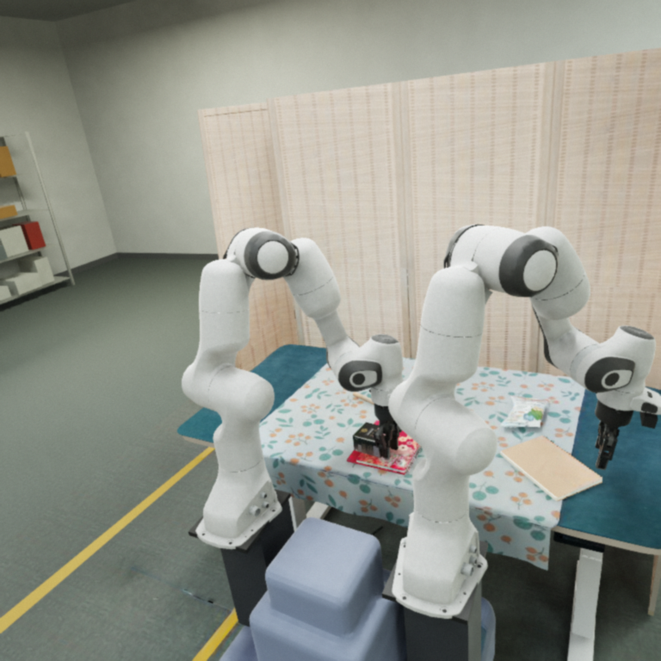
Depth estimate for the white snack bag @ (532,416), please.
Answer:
1.52m.
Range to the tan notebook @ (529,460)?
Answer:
The tan notebook @ (529,460) sits about 1.37m away.
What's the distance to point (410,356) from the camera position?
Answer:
The camera is 2.20m from point (410,356).
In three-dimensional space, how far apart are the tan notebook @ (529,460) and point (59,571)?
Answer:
Looks like 1.97m.
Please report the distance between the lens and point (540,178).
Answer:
The depth is 1.74m.
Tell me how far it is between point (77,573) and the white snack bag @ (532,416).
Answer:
The distance is about 1.92m.
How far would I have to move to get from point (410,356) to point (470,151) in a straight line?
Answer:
Looks like 0.84m.
